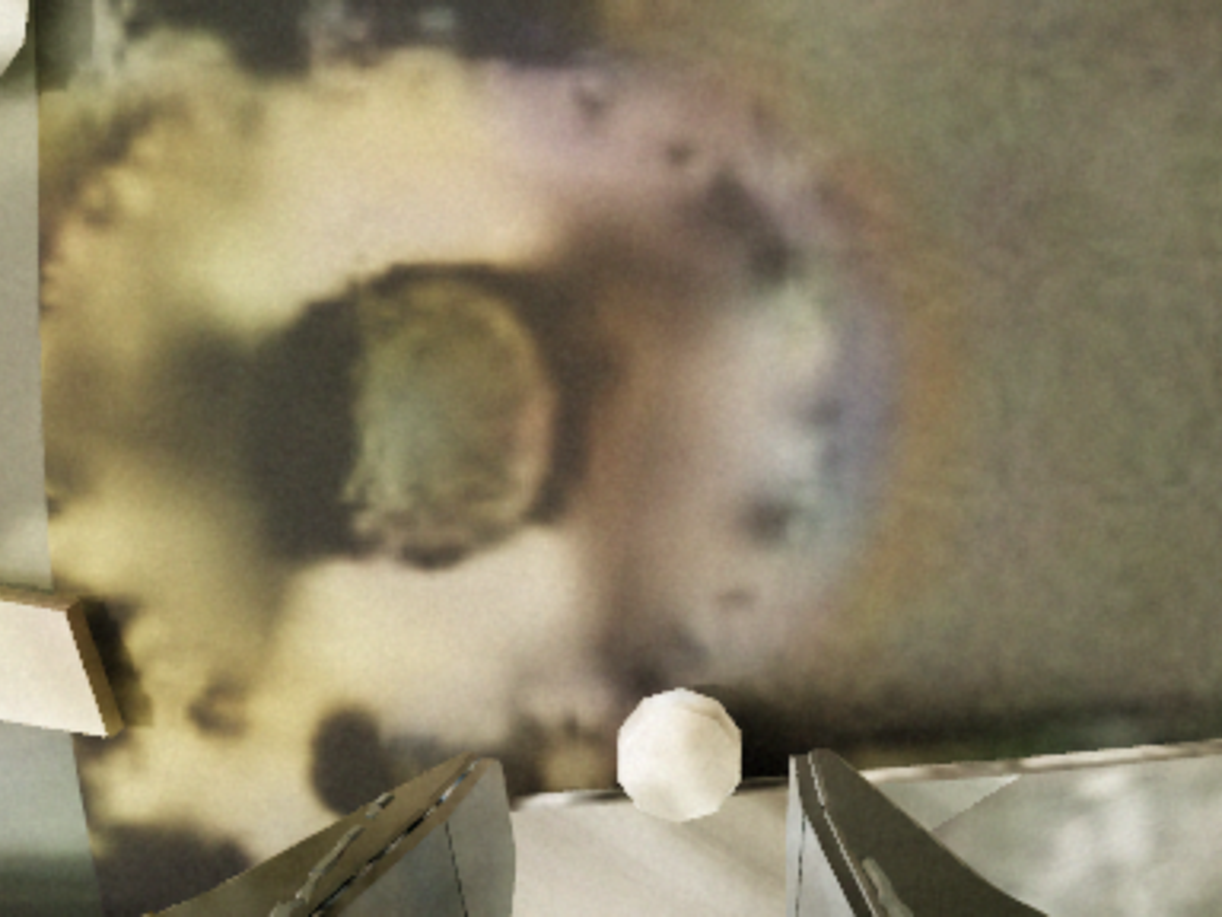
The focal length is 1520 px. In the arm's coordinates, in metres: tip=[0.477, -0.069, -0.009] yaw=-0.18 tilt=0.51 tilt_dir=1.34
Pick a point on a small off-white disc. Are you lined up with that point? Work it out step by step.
Small off-white disc: pixel (679, 781)
Spot straight below the gripper: (648, 623)
Gap right in the image ~ 0.002 m
Gap up in the image ~ -0.011 m
Image right, in the arm's axes = (cos(yaw), sin(yaw)) = (cos(-0.18), sin(-0.18)) = (0.984, -0.179)
Image up, in the arm's axes = (-sin(yaw), cos(yaw)) = (0.179, 0.984)
Move = gap right * image right + gap up * image up = 0.002 * (0.984, -0.179) + (-0.011) * (0.179, 0.984) = (0.000, -0.011) m
Target = tip + move = (0.477, -0.069) + (0.000, -0.011) = (0.477, -0.080) m
Distance to move = sqrt(0.000**2 + (-0.011)**2) = 0.011 m
Lined up (within 0.02 m)? 0.011 < 0.02, so yes
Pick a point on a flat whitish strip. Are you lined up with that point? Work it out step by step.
Flat whitish strip: pixel (58, 686)
Spot straight below the gripper: (648, 623)
Gap right in the image ~ -0.045 m
Gap up in the image ~ -0.003 m
Image right, in the arm's axes = (cos(yaw), sin(yaw)) = (cos(-0.18), sin(-0.18)) = (0.984, -0.179)
Image up, in the arm's axes = (-sin(yaw), cos(yaw)) = (0.179, 0.984)
Move = gap right * image right + gap up * image up = -0.045 * (0.984, -0.179) + (-0.003) * (0.179, 0.984) = (-0.045, 0.005) m
Target = tip + move = (0.477, -0.069) + (-0.045, 0.005) = (0.432, -0.064) m
Distance to move = sqrt((-0.045)**2 + 0.005**2) = 0.045 m
Lined up (within 0.02 m)? 0.045 >= 0.02, so no
